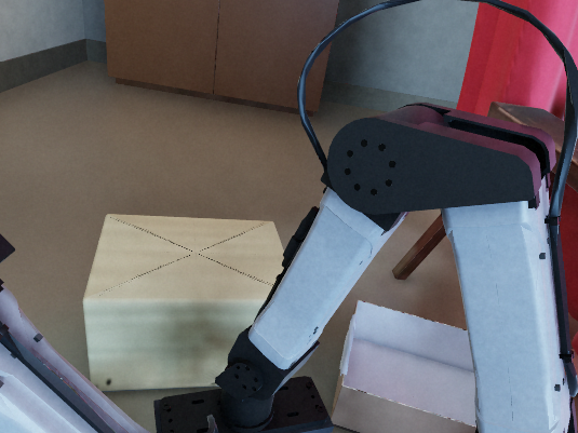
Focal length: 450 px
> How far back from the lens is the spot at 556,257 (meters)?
0.28 m
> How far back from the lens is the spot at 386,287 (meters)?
1.13 m
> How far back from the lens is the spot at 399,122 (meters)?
0.28 m
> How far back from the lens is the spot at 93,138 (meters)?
1.69 m
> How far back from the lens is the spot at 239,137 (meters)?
1.96 m
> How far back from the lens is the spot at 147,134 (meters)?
1.81 m
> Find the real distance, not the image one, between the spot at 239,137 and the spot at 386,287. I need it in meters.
1.08 m
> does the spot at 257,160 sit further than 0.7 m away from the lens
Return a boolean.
true
